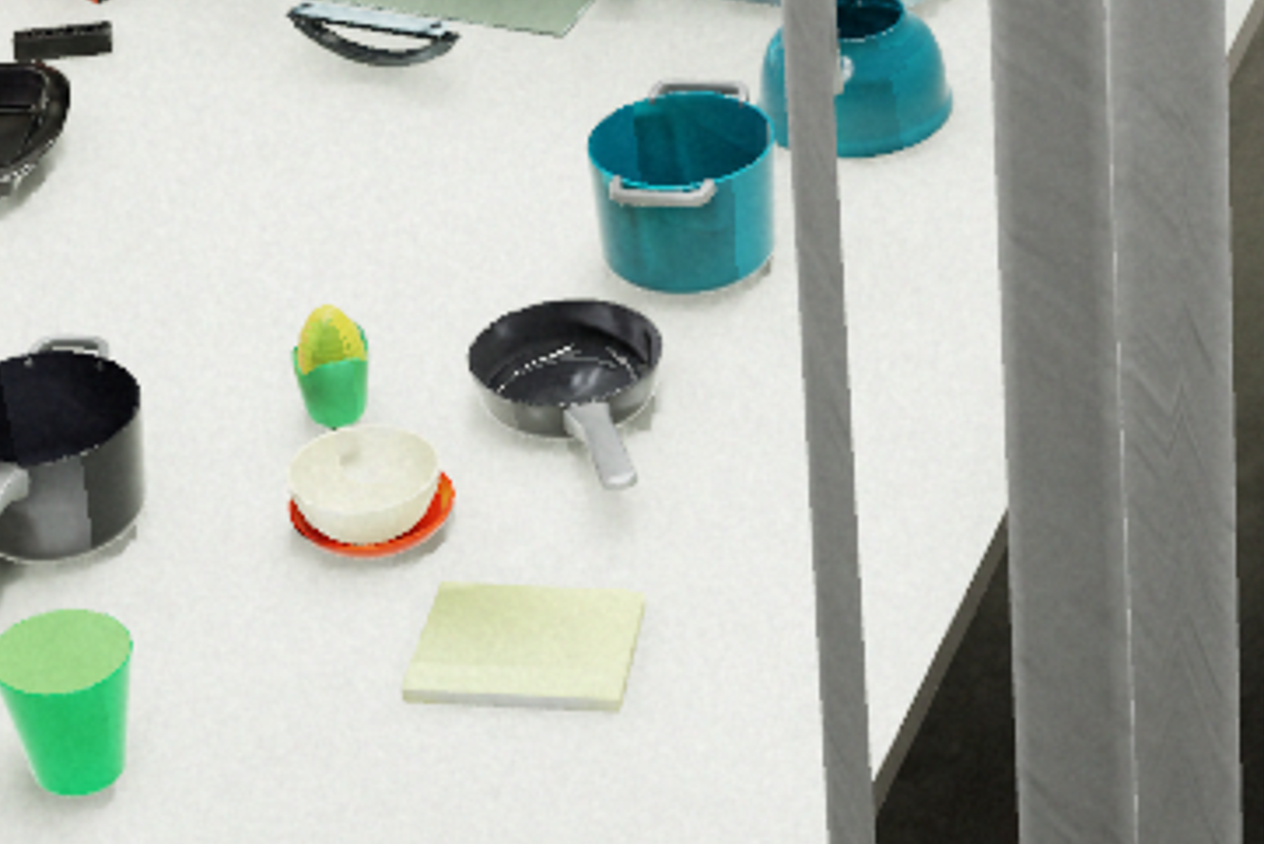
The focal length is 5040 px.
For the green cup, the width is 0.07 metres.
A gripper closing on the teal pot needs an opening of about 0.11 metres.
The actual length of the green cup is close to 0.10 metres.
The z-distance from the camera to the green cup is 2.66 metres.
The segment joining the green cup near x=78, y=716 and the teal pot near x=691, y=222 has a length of 0.56 metres.
